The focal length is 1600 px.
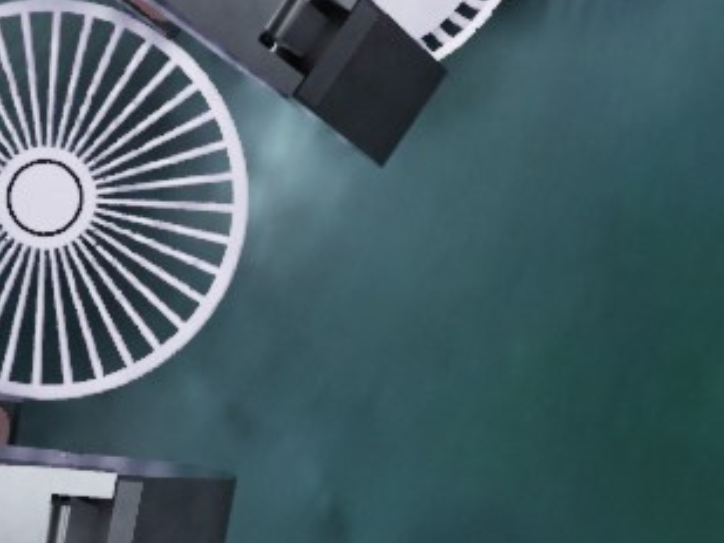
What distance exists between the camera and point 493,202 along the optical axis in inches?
26.91

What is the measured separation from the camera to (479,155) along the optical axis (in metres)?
0.684

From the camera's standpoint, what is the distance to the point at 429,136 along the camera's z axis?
0.682 metres

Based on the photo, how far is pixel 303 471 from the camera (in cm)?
66.9

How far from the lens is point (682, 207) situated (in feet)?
2.269

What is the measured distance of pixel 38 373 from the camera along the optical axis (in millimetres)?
545

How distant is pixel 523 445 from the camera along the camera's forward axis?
679 millimetres

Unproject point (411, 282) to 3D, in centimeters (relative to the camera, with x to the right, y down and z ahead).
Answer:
(2.0, 0.4, 67.8)

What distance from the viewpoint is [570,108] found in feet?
2.261

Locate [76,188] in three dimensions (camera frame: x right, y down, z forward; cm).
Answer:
(-9.8, -2.8, 54.3)

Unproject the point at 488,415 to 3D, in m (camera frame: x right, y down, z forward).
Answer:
(0.053, 0.060, 0.678)

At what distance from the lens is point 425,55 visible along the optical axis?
1.460 feet

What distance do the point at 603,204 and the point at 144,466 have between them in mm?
304
